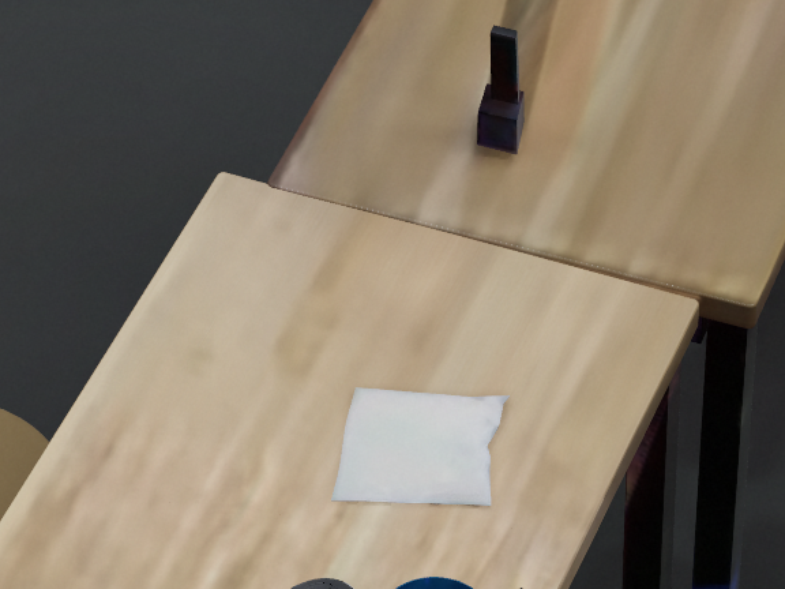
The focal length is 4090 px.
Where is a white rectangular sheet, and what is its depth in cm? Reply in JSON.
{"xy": [428, 454], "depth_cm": 449.3}
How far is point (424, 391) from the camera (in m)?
4.564
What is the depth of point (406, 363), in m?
4.595
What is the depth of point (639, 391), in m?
4.558
